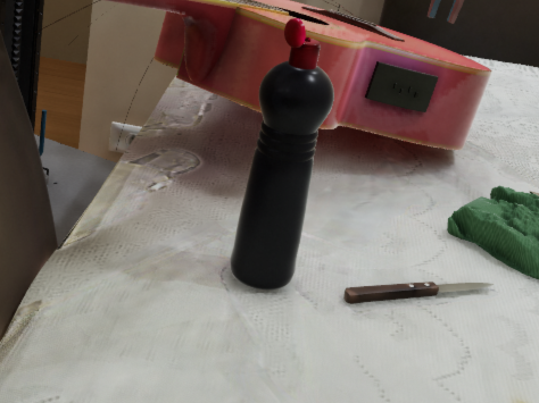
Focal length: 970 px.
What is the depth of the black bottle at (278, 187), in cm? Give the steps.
Physical size ~ 22.1 cm
Endpoints: (259, 289), (301, 69)
Size in the image = sqrt((301 - 259)**2 + (289 - 69)**2) = 224 px
Depth = focal length * physical size / size in the image = 970 * 22.1 / 224 = 95.7 cm
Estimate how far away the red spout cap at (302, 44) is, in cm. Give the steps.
Physical size ~ 4.3 cm
Endpoints: (302, 22), (302, 69)
Size in the image = 69 - 22 = 47 px
Depth = focal length * physical size / size in the image = 970 * 4.3 / 47 = 88.7 cm
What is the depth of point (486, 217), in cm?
109.5
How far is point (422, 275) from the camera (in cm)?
102.8
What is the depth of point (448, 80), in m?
1.22
